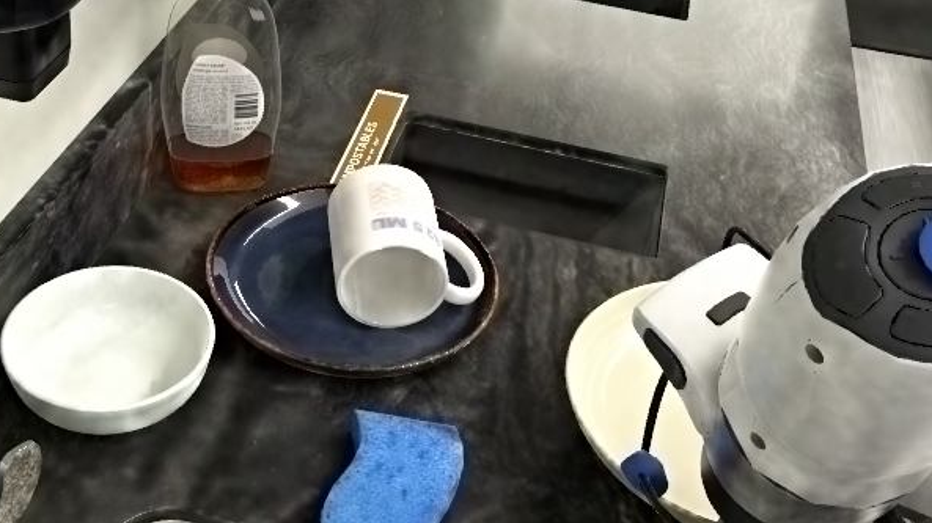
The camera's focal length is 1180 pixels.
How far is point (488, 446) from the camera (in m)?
0.790
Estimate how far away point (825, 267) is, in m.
0.379
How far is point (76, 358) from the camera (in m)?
0.815
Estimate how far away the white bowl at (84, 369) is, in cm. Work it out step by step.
True size ≈ 13.6 cm
Opposite edges: (11, 381), (210, 315)
Size in the image = √((210 - 11)² + (381 - 315)²) = 210 px
Distance = focal length × true size / size in the image = 1180 × 13.6 / 210 = 76.4 cm
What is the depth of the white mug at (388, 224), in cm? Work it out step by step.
True size ≈ 12.0 cm
Opposite edges: (368, 166), (422, 318)
Size in the image = √((422 - 368)² + (318 - 166)²) = 161 px
Distance = focal length × true size / size in the image = 1180 × 12.0 / 161 = 88.0 cm
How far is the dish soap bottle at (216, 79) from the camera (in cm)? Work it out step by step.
True size ≈ 9.5 cm
Opposite edges: (160, 79), (280, 79)
Size in the image = 280 - 160 = 120 px
Distance = focal length × true size / size in the image = 1180 × 9.5 / 120 = 93.4 cm
